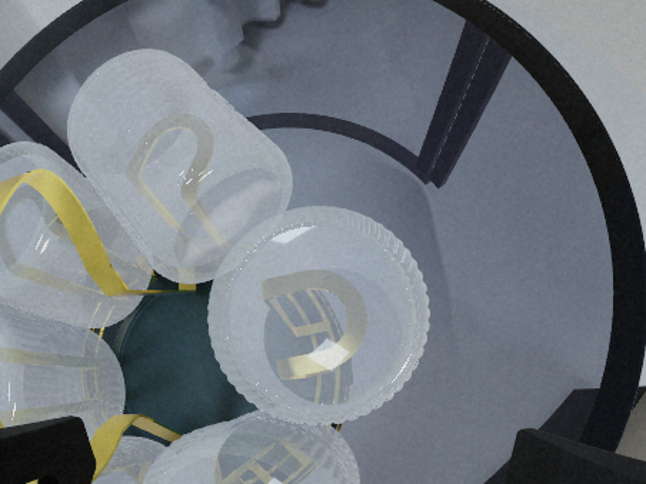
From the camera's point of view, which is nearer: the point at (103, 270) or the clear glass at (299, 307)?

the clear glass at (299, 307)

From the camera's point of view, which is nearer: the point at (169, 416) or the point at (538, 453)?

the point at (538, 453)

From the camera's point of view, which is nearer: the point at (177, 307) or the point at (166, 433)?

the point at (166, 433)

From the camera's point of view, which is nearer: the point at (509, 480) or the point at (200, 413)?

the point at (509, 480)

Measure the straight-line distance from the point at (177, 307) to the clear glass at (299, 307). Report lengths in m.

about 0.191 m

